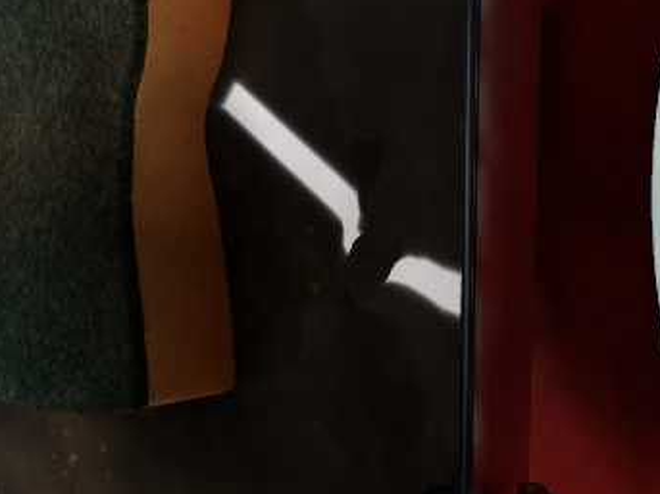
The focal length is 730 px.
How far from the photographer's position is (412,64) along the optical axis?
115mm

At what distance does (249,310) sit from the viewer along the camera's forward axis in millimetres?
137

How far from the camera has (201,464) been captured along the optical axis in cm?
14.4

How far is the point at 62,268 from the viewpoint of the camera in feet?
0.427

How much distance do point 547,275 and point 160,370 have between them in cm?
6.7

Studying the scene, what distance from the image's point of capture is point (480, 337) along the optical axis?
77 millimetres

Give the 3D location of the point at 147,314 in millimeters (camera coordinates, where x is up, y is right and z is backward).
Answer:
(-11, -30, -125)

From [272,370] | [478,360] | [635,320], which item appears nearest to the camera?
[478,360]

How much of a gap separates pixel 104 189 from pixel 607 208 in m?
0.083

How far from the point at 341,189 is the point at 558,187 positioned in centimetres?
3.7

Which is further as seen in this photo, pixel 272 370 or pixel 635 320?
pixel 272 370

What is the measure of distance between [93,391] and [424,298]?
0.056 metres

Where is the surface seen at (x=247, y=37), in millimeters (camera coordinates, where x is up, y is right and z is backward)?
(36, -14, -133)

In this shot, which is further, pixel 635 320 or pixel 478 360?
pixel 635 320

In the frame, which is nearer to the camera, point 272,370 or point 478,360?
point 478,360

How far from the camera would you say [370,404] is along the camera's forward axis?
12.2 cm

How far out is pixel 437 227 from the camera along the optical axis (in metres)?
0.115

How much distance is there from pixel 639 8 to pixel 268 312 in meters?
0.081

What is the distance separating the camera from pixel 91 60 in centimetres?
13.0

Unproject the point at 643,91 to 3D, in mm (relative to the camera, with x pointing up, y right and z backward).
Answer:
(25, 51, -113)

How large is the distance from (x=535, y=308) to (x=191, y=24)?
7.6cm

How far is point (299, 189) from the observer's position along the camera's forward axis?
12.8 centimetres

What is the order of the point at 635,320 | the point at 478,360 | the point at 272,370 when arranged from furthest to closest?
the point at 272,370 > the point at 635,320 > the point at 478,360
